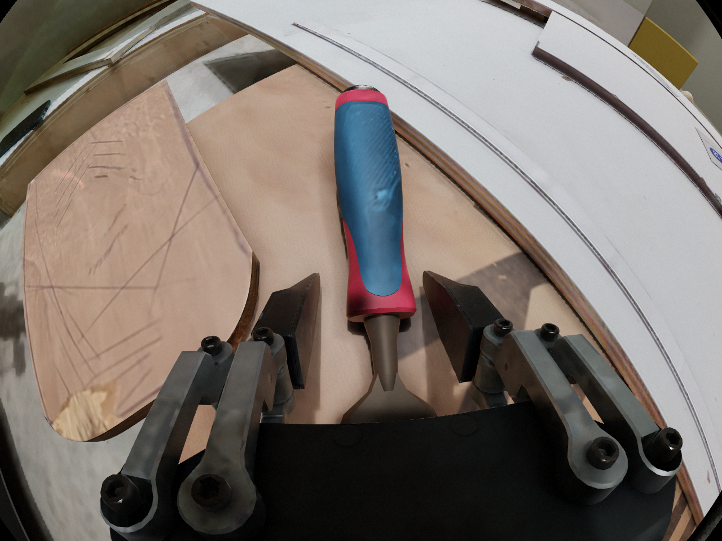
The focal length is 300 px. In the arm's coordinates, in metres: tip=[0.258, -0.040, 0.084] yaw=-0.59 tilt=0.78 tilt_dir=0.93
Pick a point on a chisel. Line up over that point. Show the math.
Chisel: at (362, 144)
Going straight down, the gripper lands at: (370, 282)
Offset right in the image ≈ -0.002 m
Offset up in the image ≈ 0.061 m
Image right, in the arm's axes = (cos(yaw), sin(yaw)) = (cos(-0.59), sin(-0.59)) = (0.831, -0.556)
Image up, in the arm's axes = (-sin(yaw), cos(yaw)) = (0.556, 0.831)
Move = offset right × image right + offset up × image up = -0.002 × (0.831, -0.556) + 0.061 × (0.556, 0.831) = (0.032, 0.052) m
New position = tip + move = (0.258, -0.040) + (0.032, 0.052) = (0.290, 0.012) m
Distance to move = √(0.032² + 0.052²) = 0.061 m
Already lined up (within 0.02 m)? 0.061 ≥ 0.02, so no
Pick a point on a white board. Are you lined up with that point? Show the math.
White board: at (621, 76)
Going straight down, the gripper lands at: (370, 282)
Offset right in the image ≈ 0.351 m
Offset up in the image ≈ 0.267 m
Image right, in the arm's axes = (cos(yaw), sin(yaw)) = (cos(-0.59), sin(-0.59)) = (0.831, -0.556)
Image up, in the arm's axes = (-sin(yaw), cos(yaw)) = (0.556, 0.831)
Move = offset right × image right + offset up × image up = 0.351 × (0.831, -0.556) + 0.267 × (0.556, 0.831) = (0.440, 0.027) m
New position = tip + move = (0.258, -0.040) + (0.440, 0.027) = (0.698, -0.013) m
Distance to move = √(0.440² + 0.027²) = 0.441 m
Lined up (within 0.02 m)? 0.441 ≥ 0.02, so no
